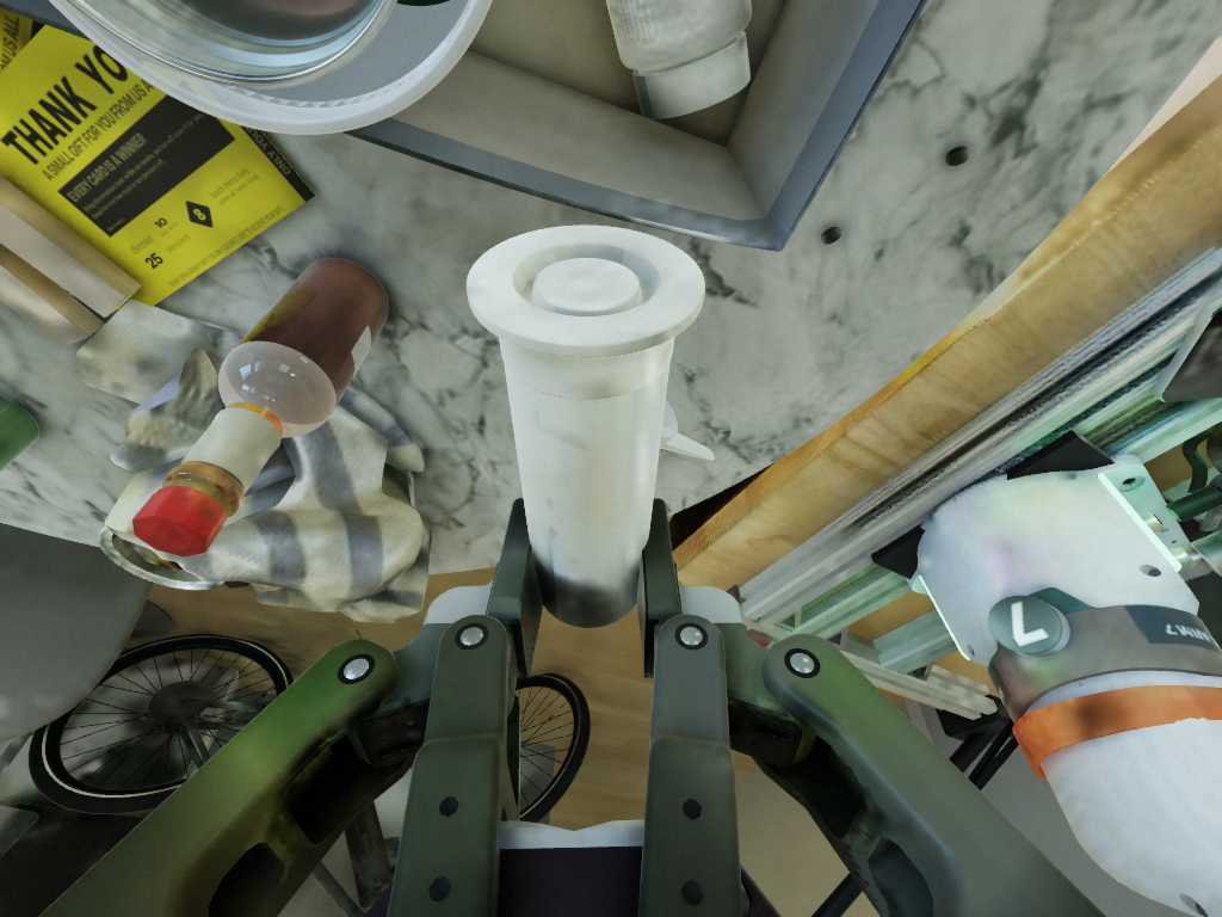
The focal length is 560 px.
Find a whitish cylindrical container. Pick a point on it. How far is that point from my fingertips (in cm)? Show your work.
Where the fingertips would meet: pixel (590, 527), depth ≈ 14.3 cm
Whitish cylindrical container: pixel (600, 296), depth ≈ 7.9 cm
Forward = object depth - fingertip depth = 7.9 - 14.3 = -6.4 cm
Right of the fingertips ≈ 0.4 cm
Down from the fingertips ≈ -4.1 cm
Distance = sqrt(forward^2 + right^2 + down^2) = sqrt((-6.4)^2 + 0.4^2 + (-4.1)^2) = 7.6 cm
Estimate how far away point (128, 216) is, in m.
0.29
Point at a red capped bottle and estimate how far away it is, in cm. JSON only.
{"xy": [283, 380], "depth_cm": 24.1}
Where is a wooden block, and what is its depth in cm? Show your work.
Location: (100, 293)
Edges: (39, 270), (71, 230)
Size in the image = sqrt((71 - 39)^2 + (270 - 230)^2) = 51 px
Physical size ≈ 2.8 cm
Distance from the camera = focal length * physical size / size in the image = 560 * 2.8 / 51 = 30.7 cm
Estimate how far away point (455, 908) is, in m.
0.06
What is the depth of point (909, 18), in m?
0.14
